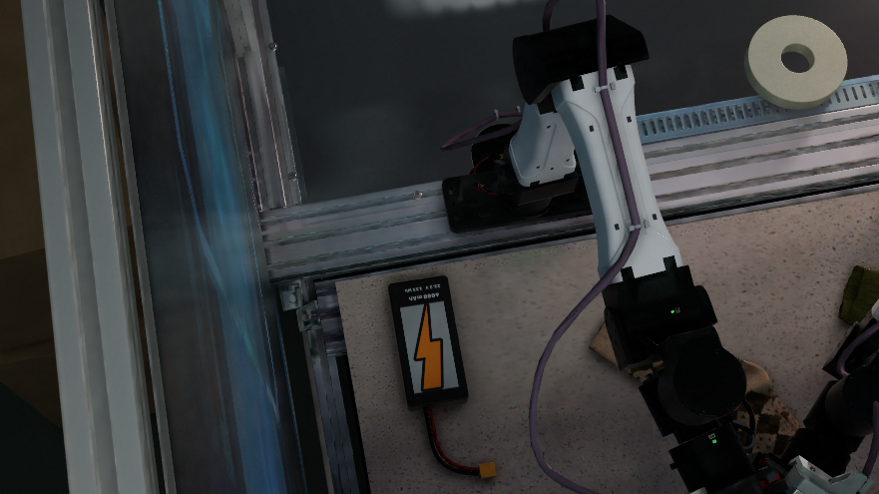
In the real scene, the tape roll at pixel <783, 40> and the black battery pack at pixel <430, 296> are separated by 0.56 metres, point to point.
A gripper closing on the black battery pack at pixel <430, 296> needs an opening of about 0.07 metres.
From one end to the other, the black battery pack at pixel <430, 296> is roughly 0.15 metres.
